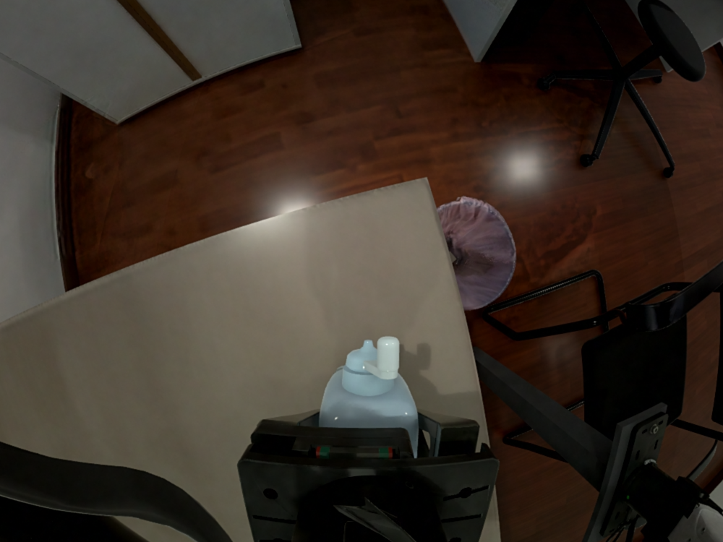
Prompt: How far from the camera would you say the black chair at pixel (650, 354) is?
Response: 56.3 cm

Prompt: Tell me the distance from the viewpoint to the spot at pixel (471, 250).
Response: 92.2 cm

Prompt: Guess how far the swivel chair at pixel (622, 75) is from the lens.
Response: 87.4 cm

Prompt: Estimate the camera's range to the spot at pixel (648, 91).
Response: 100.5 cm

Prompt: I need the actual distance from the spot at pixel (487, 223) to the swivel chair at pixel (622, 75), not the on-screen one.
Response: 105.6 cm

